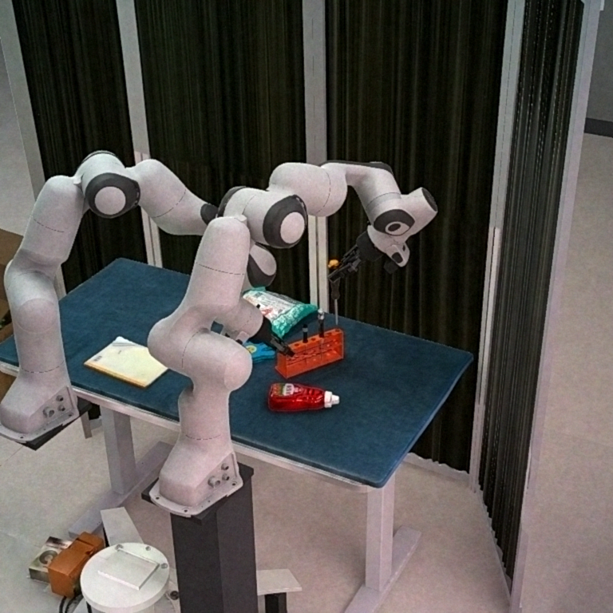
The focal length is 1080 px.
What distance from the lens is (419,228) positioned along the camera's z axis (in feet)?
8.698

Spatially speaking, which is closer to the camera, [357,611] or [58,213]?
[58,213]

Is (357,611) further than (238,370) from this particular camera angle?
Yes

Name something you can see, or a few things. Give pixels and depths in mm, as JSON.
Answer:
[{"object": "orange holder", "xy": [337, 338], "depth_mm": 2904}, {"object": "white notepad", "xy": [132, 367], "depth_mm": 2885}, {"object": "red ketchup bottle", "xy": [285, 397], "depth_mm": 2696}]

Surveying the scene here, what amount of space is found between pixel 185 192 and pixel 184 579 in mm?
941

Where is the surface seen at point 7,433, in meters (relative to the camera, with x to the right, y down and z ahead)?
(-0.728, 0.310, 2.627)

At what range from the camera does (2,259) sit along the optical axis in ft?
12.820

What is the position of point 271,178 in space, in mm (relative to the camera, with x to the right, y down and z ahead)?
(-76, -280, 2360)

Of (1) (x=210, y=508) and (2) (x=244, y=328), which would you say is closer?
(1) (x=210, y=508)

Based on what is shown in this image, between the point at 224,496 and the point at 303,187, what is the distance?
713 millimetres

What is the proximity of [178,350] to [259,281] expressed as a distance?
37.3 centimetres

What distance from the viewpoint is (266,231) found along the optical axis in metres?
2.262

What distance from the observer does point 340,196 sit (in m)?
2.410

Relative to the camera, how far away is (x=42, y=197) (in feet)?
7.999

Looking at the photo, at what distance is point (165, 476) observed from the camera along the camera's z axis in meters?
2.404

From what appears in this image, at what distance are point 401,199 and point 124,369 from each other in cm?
88.1

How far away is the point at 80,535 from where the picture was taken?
322.5cm

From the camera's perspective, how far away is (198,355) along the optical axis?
226.9 centimetres
